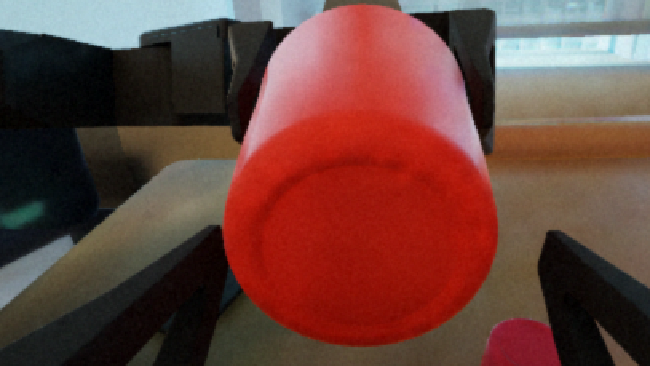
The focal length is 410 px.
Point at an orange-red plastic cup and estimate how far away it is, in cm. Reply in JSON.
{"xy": [408, 208], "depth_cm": 7.4}
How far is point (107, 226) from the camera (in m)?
0.59
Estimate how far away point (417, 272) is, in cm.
8.0
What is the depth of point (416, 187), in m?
0.07
